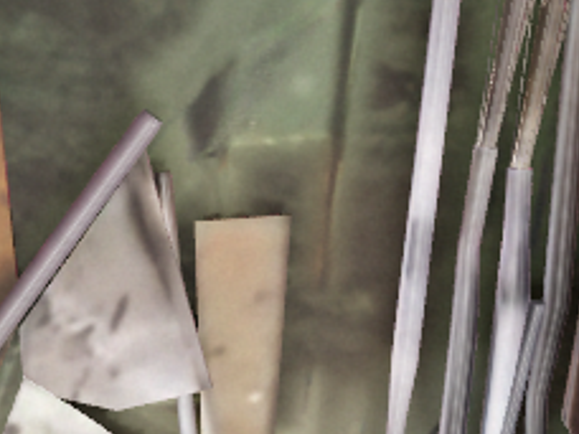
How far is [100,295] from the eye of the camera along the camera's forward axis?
248 mm

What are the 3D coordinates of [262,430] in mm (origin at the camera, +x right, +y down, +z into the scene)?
(-5, 42, 257)

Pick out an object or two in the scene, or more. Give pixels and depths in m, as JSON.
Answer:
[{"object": "thin grey rod", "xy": [422, 181], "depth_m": 0.245}, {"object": "grey paper", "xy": [130, 308], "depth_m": 0.249}]

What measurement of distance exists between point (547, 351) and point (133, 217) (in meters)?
0.083

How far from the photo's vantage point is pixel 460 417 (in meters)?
0.255

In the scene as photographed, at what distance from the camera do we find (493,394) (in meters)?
0.253

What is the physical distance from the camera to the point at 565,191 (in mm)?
246

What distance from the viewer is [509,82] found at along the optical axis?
24.2cm

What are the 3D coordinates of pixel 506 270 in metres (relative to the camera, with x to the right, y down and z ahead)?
(0.041, 0.010, 0.248)

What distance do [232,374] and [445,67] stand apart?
7.1cm

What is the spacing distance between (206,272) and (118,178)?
0.082 ft

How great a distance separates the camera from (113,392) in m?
0.253

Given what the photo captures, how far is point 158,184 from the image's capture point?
244 mm

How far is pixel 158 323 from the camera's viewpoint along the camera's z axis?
0.819ft
